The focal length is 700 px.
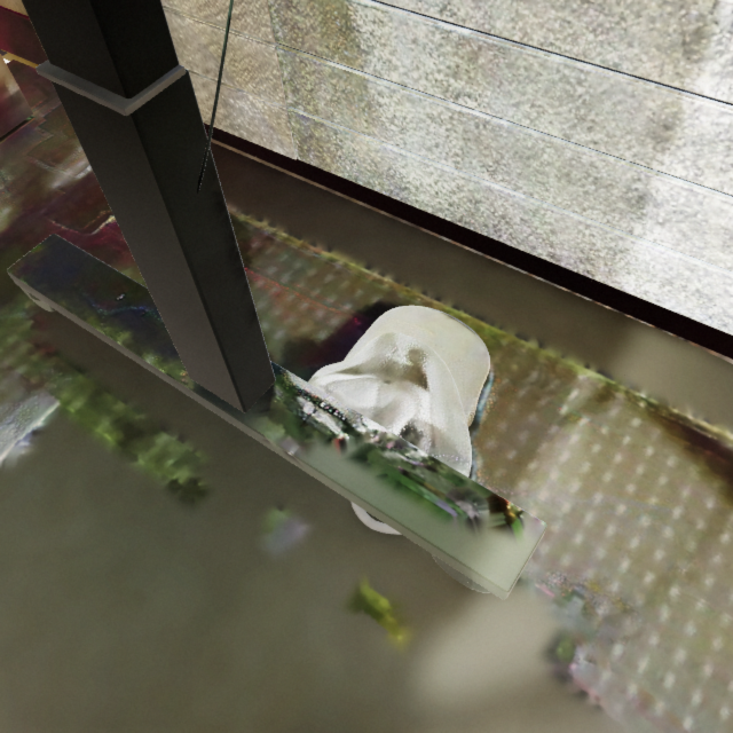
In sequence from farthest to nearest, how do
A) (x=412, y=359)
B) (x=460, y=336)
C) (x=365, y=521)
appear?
(x=460, y=336), (x=412, y=359), (x=365, y=521)

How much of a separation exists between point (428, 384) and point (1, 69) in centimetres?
88.2

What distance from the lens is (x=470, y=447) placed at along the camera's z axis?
0.772 metres

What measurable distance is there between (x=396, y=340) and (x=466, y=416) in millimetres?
118

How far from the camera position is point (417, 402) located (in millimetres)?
760

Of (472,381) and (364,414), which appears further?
(472,381)

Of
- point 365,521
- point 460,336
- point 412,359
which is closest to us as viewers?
point 365,521

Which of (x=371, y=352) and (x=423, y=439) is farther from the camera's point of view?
(x=371, y=352)

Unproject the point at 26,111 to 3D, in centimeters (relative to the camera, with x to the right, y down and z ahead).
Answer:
(-57.4, -43.1, 117.9)

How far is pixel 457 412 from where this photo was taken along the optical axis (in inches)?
30.56

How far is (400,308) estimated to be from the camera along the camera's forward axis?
0.884 m

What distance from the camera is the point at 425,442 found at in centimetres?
75.6

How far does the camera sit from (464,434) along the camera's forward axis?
0.771 m

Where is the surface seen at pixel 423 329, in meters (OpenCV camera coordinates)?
(0.069, -0.045, 0.850)

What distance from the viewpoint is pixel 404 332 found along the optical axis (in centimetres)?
85.1

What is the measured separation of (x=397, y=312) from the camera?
0.880m

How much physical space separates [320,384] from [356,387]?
0.146ft

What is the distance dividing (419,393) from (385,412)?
0.044 meters

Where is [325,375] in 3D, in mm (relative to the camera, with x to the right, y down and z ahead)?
(-47, 10, 801)

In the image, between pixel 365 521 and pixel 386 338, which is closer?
pixel 365 521

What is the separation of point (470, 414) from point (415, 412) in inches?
3.13

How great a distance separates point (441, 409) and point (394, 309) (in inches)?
6.94

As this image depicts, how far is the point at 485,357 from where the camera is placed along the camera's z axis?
842 mm
